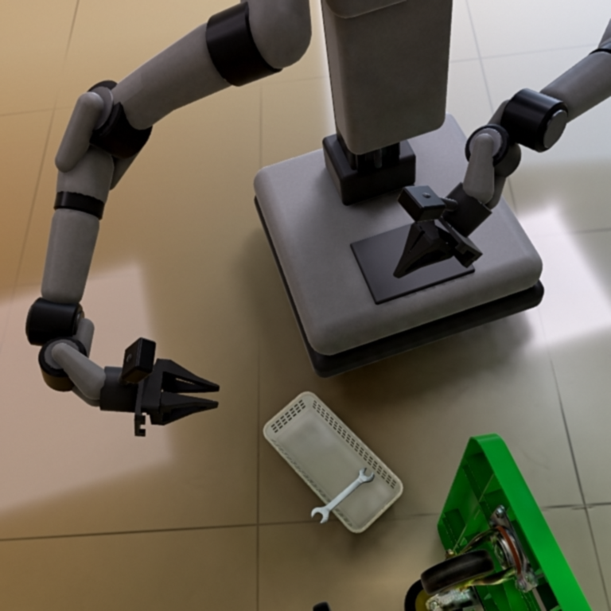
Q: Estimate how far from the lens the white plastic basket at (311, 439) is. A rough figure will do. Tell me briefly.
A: I'd say 138 cm.
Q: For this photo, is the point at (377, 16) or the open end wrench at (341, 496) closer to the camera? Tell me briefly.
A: Should be the point at (377, 16).
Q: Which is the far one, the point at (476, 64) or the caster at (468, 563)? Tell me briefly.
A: The more distant is the point at (476, 64).
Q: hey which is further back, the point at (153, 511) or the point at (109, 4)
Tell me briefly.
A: The farther one is the point at (109, 4).
